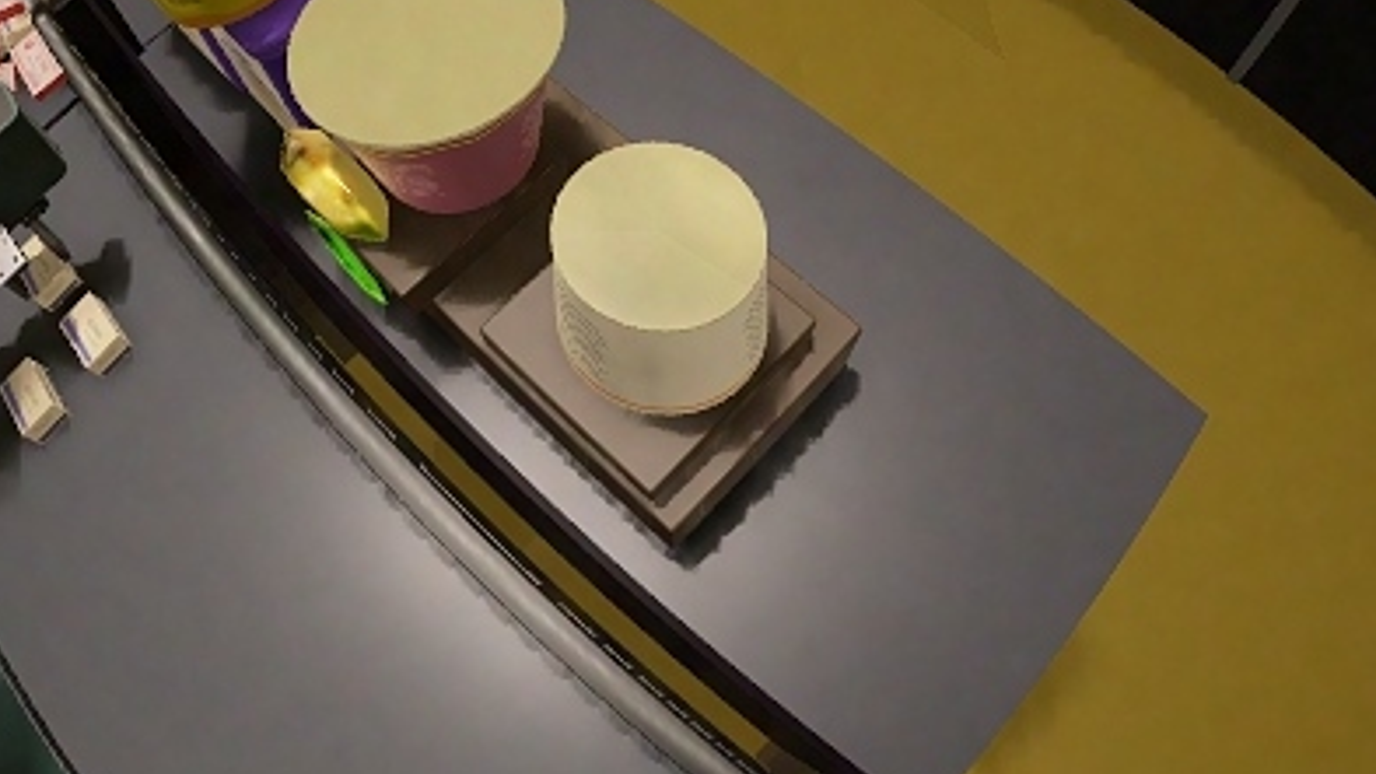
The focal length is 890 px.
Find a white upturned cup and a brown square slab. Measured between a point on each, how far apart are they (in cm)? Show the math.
White upturned cup: at (621, 316), depth ≈ 40.3 cm
Brown square slab: at (621, 439), depth ≈ 47.9 cm
Offset in the image plane ≈ 6.9 cm
Depth offset = 47.9 - 40.3 = 7.6 cm
Total distance = sqrt(offset in the image plane^2 + depth offset^2) = sqrt(6.9^2 + 7.6^2) = 10.3 cm
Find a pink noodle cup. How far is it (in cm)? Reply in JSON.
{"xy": [481, 8], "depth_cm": 45.9}
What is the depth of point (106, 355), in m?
0.561
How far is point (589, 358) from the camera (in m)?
0.459
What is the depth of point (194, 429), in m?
0.560
